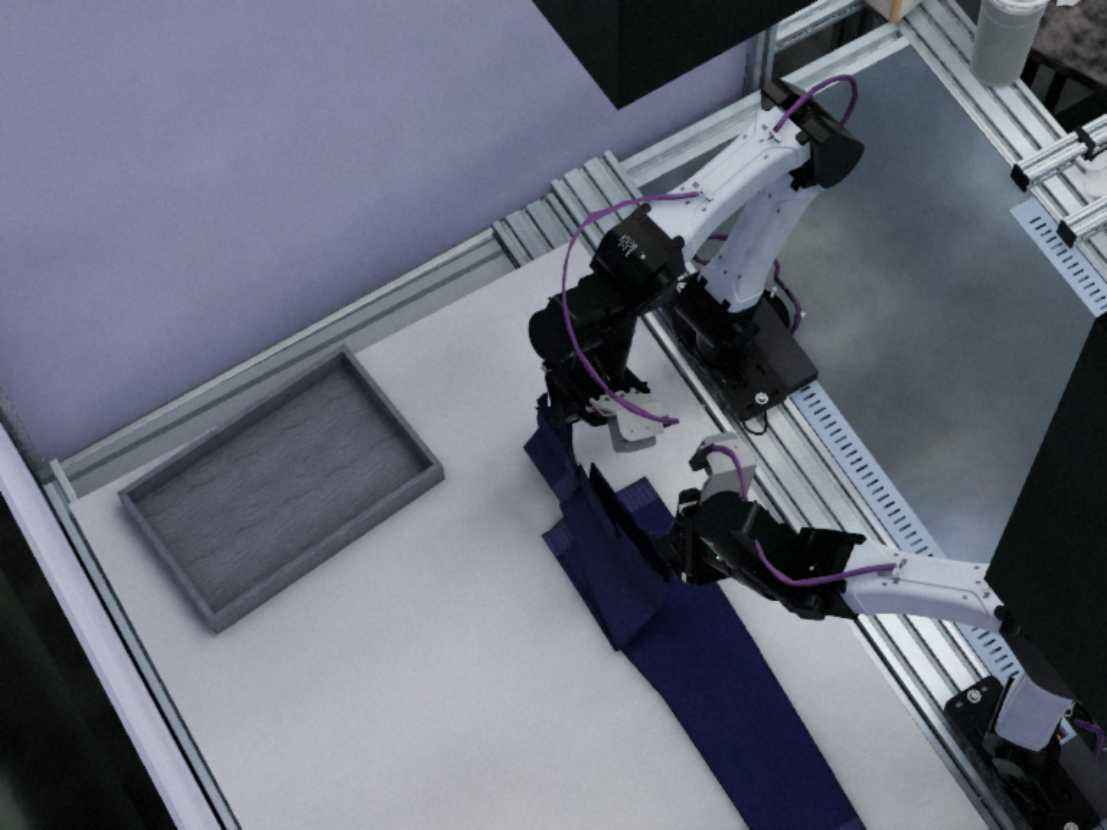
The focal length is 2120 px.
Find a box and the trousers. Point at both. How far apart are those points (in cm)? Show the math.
Box: pixel (221, 500), depth: about 250.4 cm
Trousers: pixel (743, 725), depth: about 236.8 cm
Offset in the image plane: about 65.1 cm
Depth offset = 250.4 - 236.8 = 13.6 cm
Straight-line distance = sqrt(offset in the image plane^2 + depth offset^2) = sqrt(65.1^2 + 13.6^2) = 66.5 cm
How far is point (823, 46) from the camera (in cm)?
369.0
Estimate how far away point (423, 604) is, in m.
2.446
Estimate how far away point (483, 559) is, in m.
2.468
